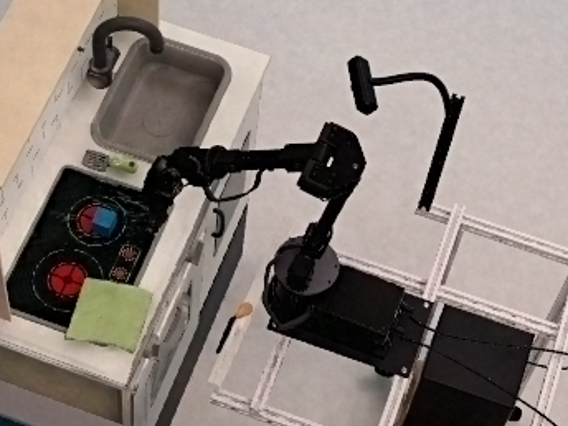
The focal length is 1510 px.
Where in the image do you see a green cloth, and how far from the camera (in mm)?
[96,317], 2273 mm

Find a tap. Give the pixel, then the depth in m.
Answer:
[104,76], 2.473 m

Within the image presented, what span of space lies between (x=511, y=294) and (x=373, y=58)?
2.138 ft

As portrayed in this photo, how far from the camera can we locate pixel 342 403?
2.990 meters

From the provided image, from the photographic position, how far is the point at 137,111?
100.99 inches

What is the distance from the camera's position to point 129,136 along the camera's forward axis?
2.538 m

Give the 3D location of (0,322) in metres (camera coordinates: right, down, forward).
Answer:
(-0.428, 0.166, 2.271)

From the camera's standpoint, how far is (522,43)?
3490mm

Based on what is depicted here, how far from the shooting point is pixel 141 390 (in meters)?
2.408

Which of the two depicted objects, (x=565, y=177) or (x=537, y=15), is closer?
(x=565, y=177)

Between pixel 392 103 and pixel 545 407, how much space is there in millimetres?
1210

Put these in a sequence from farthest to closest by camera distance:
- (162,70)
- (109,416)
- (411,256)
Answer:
(411,256) > (162,70) > (109,416)

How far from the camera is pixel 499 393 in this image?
2.642 metres

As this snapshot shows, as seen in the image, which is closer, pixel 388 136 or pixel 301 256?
pixel 301 256

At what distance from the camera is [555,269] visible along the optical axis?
10.454 feet

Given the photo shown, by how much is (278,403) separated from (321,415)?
8.7cm

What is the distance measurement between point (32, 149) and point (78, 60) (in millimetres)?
184

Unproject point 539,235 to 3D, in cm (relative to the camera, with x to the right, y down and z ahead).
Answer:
(54.3, 4.7, 322.7)

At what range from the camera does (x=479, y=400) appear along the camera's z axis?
2645 mm
